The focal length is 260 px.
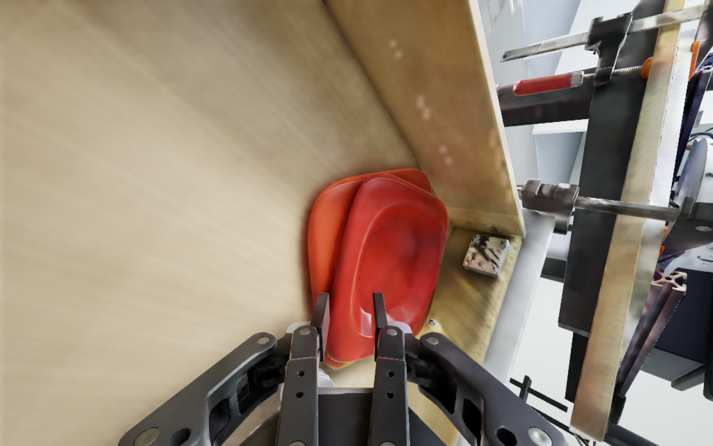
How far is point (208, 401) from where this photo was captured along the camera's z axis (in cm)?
9.1

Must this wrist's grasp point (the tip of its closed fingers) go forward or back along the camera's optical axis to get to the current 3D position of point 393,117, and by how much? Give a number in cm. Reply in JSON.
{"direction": "forward", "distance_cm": 4.1}

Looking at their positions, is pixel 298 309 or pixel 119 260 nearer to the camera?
pixel 119 260

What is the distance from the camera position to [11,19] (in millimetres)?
80

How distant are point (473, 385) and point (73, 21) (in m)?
0.19

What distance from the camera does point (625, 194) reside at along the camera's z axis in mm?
261

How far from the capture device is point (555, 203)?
26.4 cm

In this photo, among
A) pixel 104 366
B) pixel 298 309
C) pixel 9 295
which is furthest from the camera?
pixel 298 309

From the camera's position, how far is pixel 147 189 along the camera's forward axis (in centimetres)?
10.9

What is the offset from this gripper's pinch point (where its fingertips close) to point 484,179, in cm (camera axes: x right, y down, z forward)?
(11.8, -9.4, 5.6)

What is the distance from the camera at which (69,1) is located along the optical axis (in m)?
0.09

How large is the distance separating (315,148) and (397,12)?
87 millimetres

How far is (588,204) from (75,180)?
0.36m

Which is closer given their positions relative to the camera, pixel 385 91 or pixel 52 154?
pixel 52 154

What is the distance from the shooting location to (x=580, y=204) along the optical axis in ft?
0.84

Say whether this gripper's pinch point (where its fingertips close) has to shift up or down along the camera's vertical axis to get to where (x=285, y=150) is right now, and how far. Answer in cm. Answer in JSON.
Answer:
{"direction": "up", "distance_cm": 9.8}

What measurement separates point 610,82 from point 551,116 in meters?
0.09

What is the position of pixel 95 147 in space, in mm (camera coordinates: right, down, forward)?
(-99, -29, 97)

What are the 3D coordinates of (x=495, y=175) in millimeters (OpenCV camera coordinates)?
(118, -40, 217)

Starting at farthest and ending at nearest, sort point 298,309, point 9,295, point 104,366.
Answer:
point 298,309 → point 104,366 → point 9,295

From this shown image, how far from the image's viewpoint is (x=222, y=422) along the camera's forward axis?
0.332 feet

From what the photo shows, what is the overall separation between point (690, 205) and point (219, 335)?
347 millimetres

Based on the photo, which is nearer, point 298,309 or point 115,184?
point 115,184

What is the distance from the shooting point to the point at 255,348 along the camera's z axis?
0.373 feet

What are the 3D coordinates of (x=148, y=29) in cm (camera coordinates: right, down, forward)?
(-8.3, -7.7, 10.2)

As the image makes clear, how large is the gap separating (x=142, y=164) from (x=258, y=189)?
0.167ft

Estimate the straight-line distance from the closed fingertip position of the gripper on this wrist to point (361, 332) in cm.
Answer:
4.4
